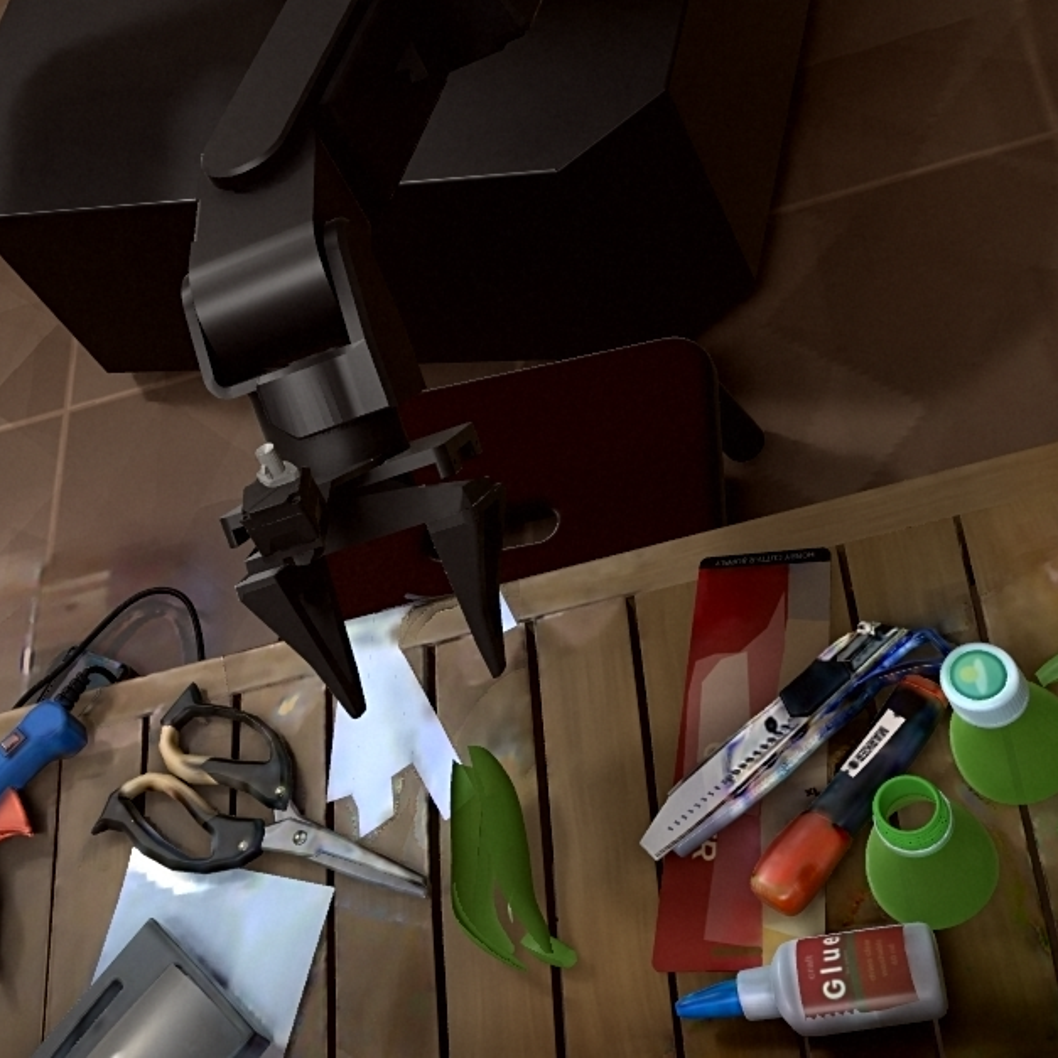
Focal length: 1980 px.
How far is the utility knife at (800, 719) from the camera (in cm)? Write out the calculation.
True size ≈ 14.7 cm
Edges: (646, 831), (924, 629)
Apparent size = sqrt((924 - 646)^2 + (831 - 629)^2) = 344 px
Depth = focal length * true size / apparent size = 1980 * 14.7 / 344 = 84.6 cm
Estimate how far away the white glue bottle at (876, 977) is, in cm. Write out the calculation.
True size ≈ 6.4 cm
Edges: (774, 992), (941, 968)
Apparent size = sqrt((941 - 774)^2 + (992 - 968)^2) = 169 px
Depth = focal length * true size / apparent size = 1980 * 6.4 / 169 = 75.0 cm
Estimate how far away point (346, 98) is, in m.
0.861
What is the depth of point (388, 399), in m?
0.792
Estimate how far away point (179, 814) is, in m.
0.977
